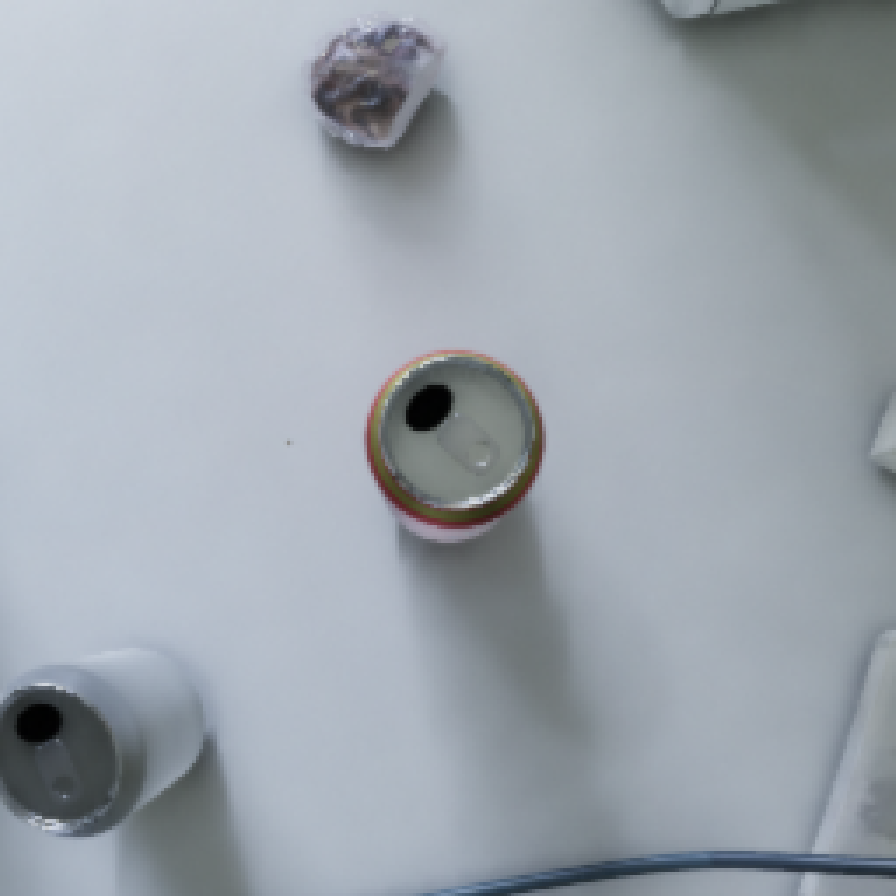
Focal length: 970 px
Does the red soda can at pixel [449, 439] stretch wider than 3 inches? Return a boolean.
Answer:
False
